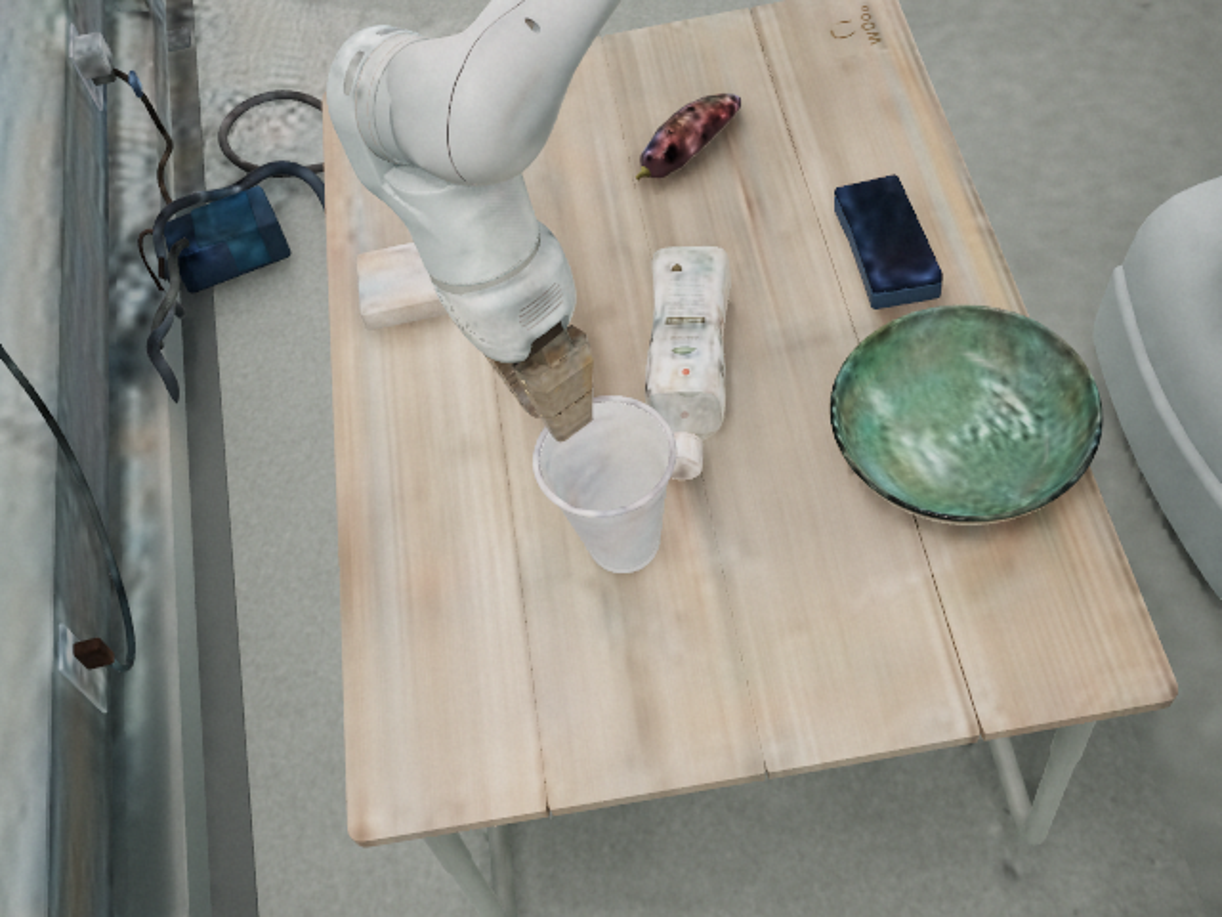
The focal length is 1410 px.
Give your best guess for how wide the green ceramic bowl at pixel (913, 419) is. 20.4 cm
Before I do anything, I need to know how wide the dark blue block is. 6.3 cm
